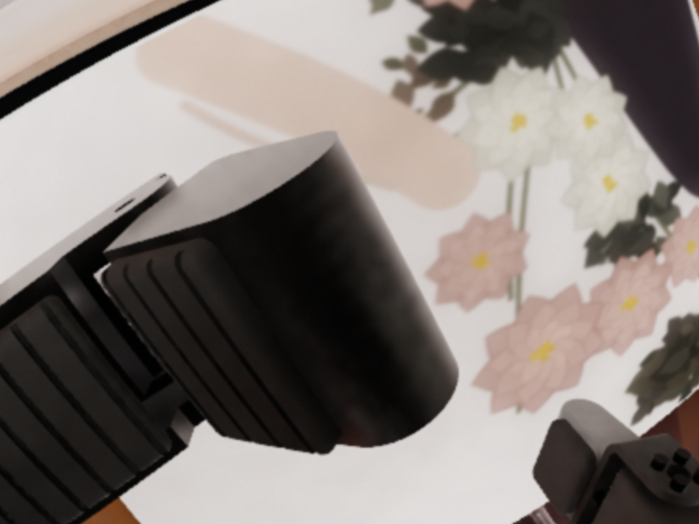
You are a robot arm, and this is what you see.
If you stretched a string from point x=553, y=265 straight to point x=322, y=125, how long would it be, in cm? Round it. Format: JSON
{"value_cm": 8}
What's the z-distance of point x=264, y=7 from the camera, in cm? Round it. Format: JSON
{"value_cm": 13}
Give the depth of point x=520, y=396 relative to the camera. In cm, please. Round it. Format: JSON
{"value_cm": 18}
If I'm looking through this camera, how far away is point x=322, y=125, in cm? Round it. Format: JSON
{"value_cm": 14}
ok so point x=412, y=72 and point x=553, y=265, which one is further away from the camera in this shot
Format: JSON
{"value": "point x=553, y=265"}
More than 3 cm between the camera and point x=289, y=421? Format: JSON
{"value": true}
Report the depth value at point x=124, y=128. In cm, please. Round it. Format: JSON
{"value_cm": 13}
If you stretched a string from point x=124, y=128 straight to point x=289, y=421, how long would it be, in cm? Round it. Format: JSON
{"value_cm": 11}
